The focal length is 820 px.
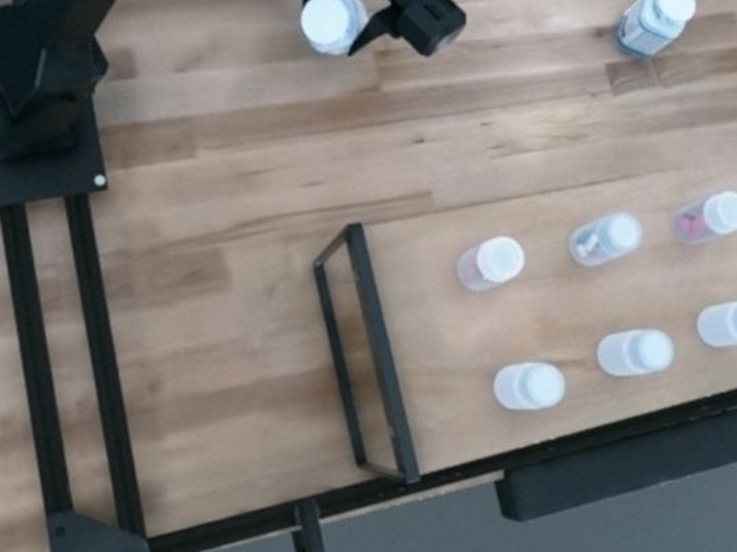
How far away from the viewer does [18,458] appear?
0.698 m

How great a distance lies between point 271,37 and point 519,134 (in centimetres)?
27.6

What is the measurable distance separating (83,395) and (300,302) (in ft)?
0.680

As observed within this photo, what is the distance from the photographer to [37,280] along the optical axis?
724mm

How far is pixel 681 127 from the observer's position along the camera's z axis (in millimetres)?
900

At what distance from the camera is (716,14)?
93.7cm

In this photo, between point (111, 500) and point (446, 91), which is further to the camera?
point (446, 91)

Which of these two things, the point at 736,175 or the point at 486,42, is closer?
the point at 736,175

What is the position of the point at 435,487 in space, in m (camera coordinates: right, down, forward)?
(0.061, 0.193, 0.754)

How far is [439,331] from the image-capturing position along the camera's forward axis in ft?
2.116

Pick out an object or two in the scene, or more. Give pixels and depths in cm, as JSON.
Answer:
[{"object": "small white medicine bottle", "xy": [607, 358], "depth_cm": 65.3}]

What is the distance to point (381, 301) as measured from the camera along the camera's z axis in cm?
63.8

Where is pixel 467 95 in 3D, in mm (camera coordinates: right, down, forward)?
(103, -189, 847)

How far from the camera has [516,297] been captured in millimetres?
664

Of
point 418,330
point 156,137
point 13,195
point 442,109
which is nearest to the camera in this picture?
point 418,330

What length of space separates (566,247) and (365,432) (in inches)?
10.01

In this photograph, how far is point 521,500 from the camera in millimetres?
778

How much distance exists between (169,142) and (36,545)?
36.9 cm
